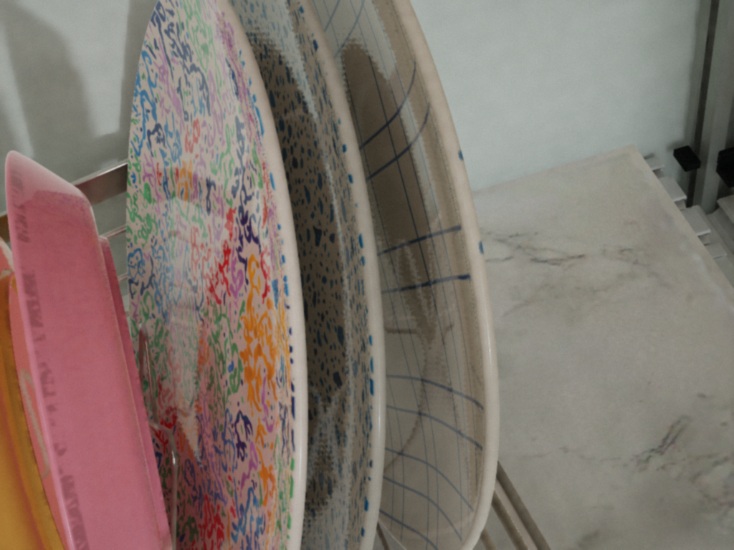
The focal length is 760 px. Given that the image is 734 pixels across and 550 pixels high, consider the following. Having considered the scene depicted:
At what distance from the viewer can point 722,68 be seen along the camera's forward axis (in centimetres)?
40.8

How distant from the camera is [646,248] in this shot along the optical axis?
1.385 ft

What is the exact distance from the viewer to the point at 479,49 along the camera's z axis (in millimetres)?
407

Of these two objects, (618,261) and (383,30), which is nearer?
(383,30)

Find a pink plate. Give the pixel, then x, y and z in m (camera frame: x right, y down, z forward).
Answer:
(79, 387), at (-0.080, 0.031, 0.211)

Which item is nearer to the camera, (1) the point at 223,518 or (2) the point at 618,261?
(1) the point at 223,518

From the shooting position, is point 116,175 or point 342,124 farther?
point 116,175

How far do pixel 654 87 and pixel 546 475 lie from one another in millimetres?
241

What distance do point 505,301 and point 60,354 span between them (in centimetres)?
26.5

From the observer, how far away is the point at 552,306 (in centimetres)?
41.1

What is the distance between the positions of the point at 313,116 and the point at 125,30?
0.19 metres

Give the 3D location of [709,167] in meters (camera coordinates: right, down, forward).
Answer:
(0.208, -0.065, 0.461)

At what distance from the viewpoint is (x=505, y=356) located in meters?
0.40

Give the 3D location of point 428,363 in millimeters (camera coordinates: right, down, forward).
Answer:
(20, 28, 244)

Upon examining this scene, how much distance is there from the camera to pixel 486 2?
0.39m

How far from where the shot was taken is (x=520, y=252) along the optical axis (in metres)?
0.44

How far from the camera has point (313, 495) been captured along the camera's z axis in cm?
25.6

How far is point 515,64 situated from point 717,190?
16.2 cm
